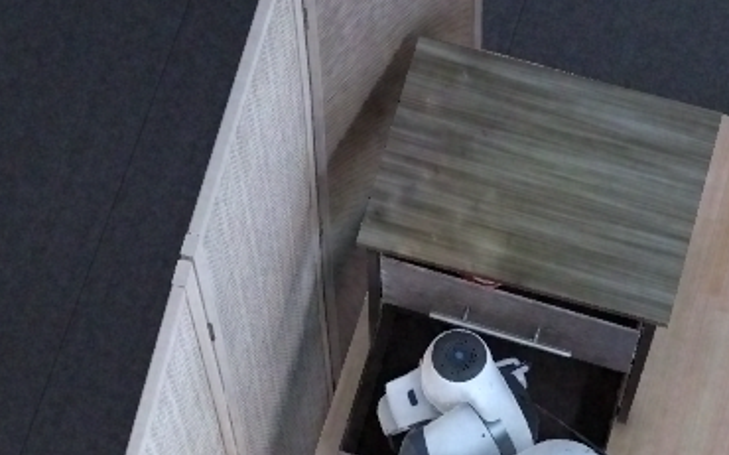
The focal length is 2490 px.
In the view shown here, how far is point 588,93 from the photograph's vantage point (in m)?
3.214

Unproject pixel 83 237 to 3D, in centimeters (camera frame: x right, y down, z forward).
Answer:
(-50.7, 1.8, 449.8)

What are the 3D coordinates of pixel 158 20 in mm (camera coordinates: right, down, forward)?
(-384, -386, 4650)

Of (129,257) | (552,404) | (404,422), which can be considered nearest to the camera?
(404,422)

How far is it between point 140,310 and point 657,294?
1535 mm

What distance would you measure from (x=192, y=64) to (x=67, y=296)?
1.647 ft

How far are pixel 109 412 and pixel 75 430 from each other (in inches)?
2.60

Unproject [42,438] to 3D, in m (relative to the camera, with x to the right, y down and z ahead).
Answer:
(-0.565, 0.369, 4.364)

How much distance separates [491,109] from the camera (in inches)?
126.28

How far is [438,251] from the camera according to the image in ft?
10.303

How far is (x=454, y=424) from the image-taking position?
10.129 feet

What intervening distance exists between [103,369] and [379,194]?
1.361 m

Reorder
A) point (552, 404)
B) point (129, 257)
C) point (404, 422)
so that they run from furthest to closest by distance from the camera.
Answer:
1. point (129, 257)
2. point (552, 404)
3. point (404, 422)

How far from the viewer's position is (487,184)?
317.1 centimetres

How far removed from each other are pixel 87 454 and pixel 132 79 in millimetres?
719

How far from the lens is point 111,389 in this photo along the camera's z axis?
4.394m

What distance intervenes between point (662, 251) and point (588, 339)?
6.54 inches

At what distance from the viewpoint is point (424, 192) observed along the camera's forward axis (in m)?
3.169

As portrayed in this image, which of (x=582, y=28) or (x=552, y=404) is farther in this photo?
(x=582, y=28)

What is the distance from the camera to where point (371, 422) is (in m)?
3.504

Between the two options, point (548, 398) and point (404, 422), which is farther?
point (548, 398)

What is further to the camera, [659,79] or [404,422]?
[659,79]

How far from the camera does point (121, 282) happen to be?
446.5 centimetres
